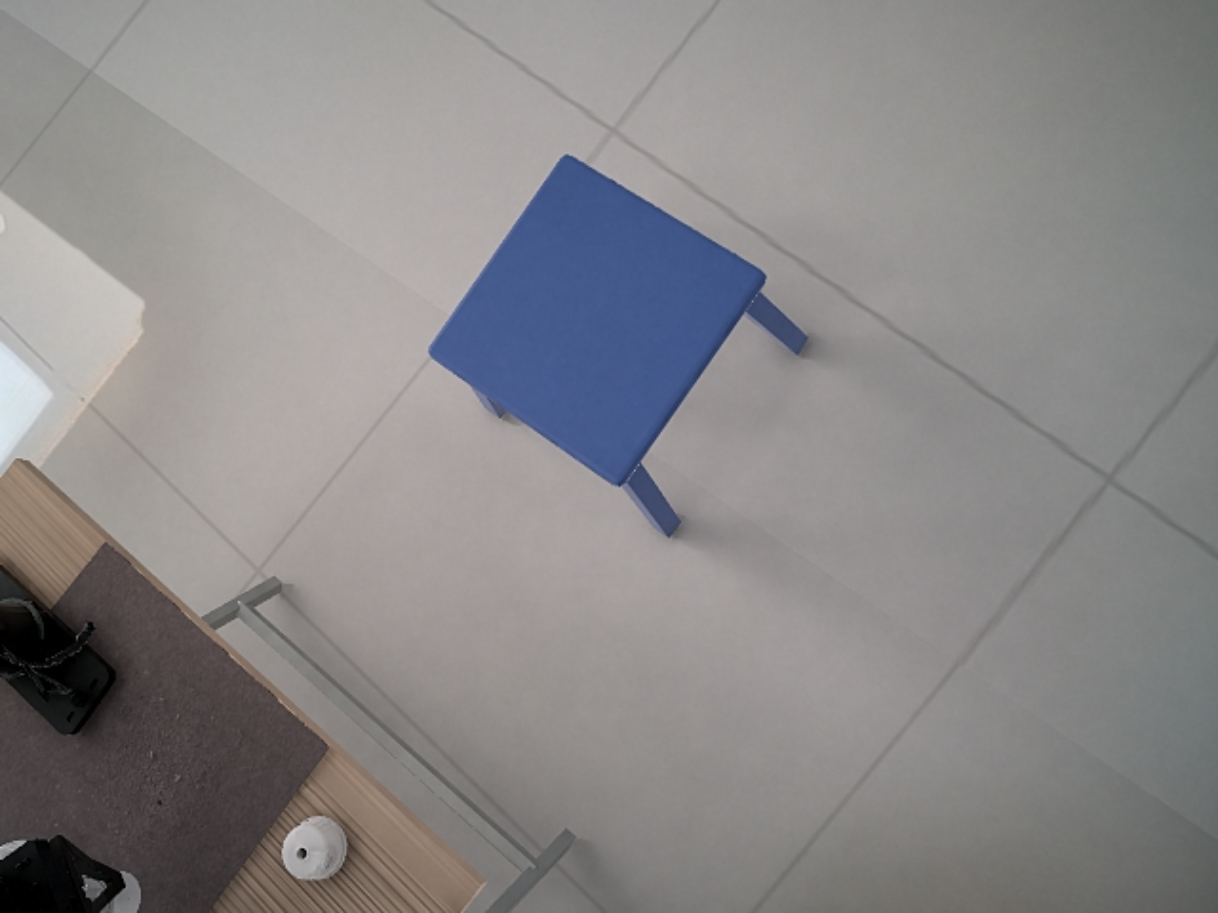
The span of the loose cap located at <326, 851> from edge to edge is 2.0 in.
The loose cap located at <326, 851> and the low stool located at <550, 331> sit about 22.8 in from each other.
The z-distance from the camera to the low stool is 46.8 in.
